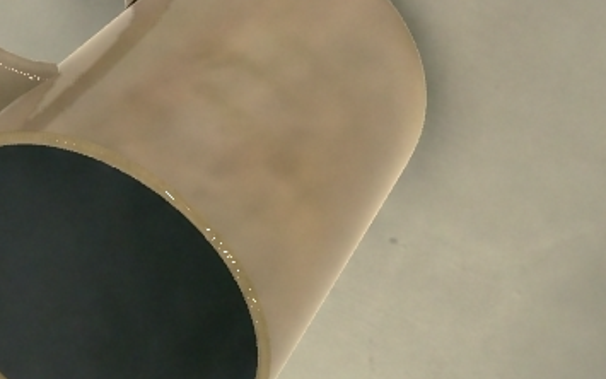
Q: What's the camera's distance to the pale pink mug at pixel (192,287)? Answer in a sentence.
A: The camera depth at the pale pink mug at pixel (192,287) is 0.334 m.
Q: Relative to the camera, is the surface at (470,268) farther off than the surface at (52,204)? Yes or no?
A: yes
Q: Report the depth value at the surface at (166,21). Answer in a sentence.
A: Along the camera's viewing axis, the surface at (166,21) is 0.285 m out.
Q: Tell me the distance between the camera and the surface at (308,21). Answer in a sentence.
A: The surface at (308,21) is at a depth of 0.297 m.
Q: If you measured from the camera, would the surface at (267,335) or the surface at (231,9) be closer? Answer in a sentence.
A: Between the surface at (267,335) and the surface at (231,9), the one that comes first in depth is the surface at (267,335).
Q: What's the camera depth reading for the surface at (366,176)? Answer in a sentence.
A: Measured from the camera, the surface at (366,176) is 0.295 m away.
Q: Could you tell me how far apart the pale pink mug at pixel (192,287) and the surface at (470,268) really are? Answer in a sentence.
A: The vector from the pale pink mug at pixel (192,287) to the surface at (470,268) has a length of 0.090 m.
